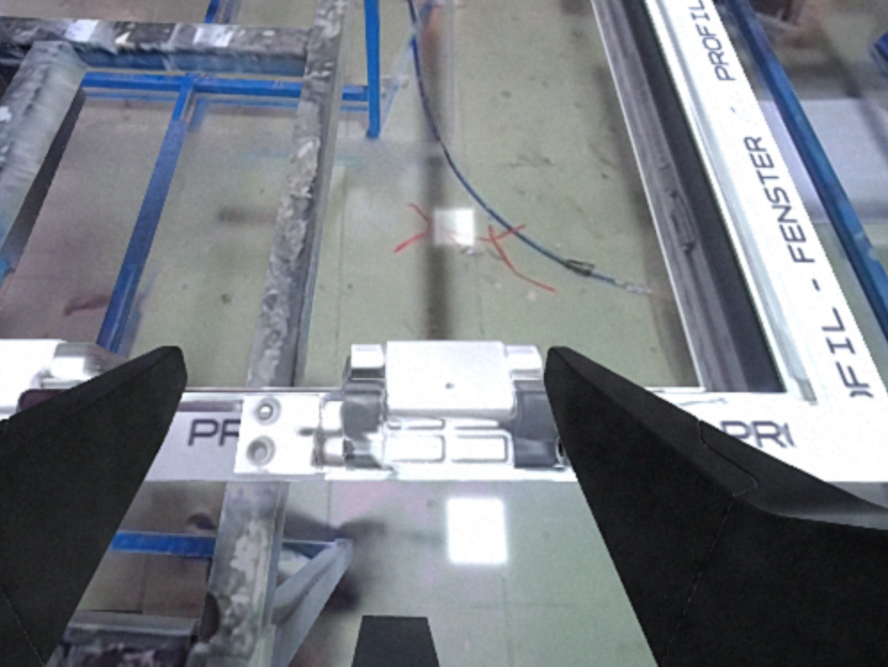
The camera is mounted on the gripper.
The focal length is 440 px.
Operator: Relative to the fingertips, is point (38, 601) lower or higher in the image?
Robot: lower
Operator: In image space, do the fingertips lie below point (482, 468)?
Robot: no
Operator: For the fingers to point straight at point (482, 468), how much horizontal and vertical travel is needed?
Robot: right by 6.1cm / down by 14.8cm
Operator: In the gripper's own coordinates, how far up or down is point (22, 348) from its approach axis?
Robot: down by 8.2cm
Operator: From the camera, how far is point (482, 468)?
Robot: about 26.5cm
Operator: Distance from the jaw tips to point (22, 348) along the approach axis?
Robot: about 13.8cm
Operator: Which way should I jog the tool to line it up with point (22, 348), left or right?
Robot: left
